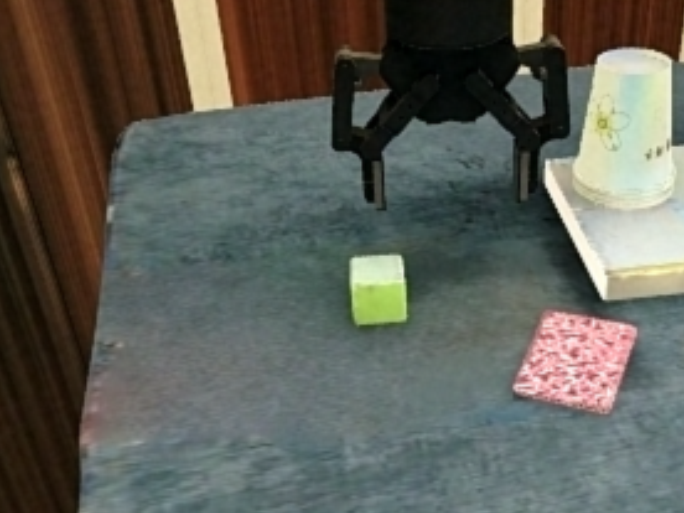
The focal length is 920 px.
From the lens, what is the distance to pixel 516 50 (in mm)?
547

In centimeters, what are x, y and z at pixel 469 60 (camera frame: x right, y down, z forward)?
(7.6, -11.5, 54.5)

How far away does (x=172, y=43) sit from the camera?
1.278 meters

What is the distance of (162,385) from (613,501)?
29.1 cm

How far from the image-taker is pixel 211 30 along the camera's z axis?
1.308 meters

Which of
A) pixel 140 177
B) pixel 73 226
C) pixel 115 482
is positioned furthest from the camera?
pixel 73 226

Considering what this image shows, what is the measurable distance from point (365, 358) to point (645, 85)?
0.921 feet

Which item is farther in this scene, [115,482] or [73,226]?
[73,226]

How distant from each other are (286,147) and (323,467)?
16.99 inches

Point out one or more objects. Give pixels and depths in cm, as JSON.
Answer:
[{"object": "white paper cups", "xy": [625, 152], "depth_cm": 67.5}, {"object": "pink speckled slab", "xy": [568, 365], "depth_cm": 56.9}]

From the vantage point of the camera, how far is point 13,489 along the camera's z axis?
1249 millimetres

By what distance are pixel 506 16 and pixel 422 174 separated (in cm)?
30.5

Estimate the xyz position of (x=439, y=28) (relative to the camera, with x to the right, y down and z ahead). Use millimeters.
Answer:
(55, -124, 510)

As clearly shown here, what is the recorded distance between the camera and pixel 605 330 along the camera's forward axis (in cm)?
59.6

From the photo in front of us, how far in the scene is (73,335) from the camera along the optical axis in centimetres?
126.5

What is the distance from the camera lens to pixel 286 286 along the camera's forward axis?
685mm

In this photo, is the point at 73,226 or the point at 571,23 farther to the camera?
the point at 571,23

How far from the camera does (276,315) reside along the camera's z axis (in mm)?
654
